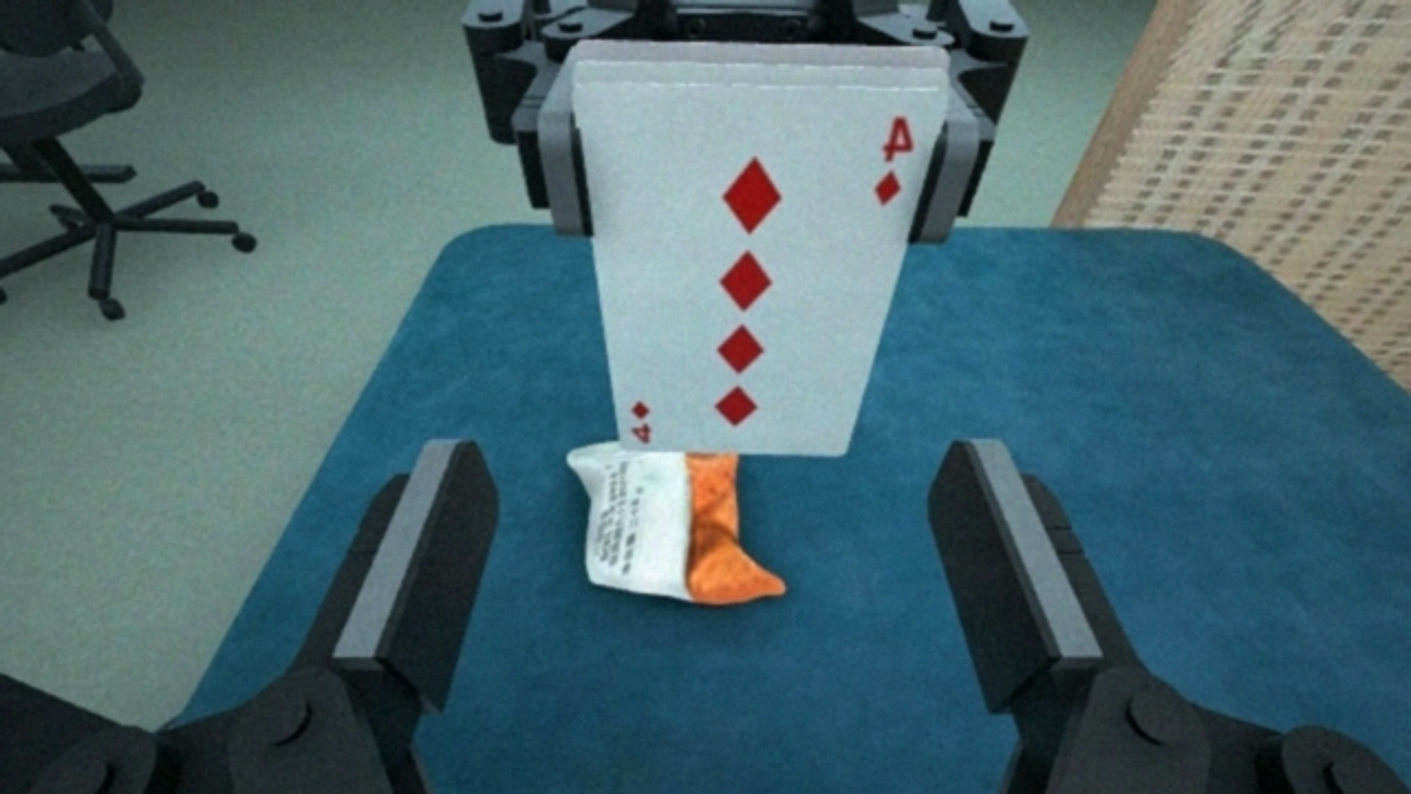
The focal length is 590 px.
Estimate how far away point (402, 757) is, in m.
0.080
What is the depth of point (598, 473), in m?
0.316
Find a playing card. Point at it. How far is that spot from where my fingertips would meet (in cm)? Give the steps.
Where the fingertips would meet: pixel (713, 451), depth ≈ 11.0 cm
Playing card: pixel (739, 274), depth ≈ 11.2 cm
Forward = object depth − fingertip depth = 11.2 − 11.0 = 0.2 cm
Right of the fingertips ≈ 0.5 cm
Down from the fingertips ≈ -3.3 cm
Distance = √(forward² + right² + down²) = √(0.2² + 0.5² + (-3.3)²) = 3.3 cm
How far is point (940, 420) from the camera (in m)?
0.384
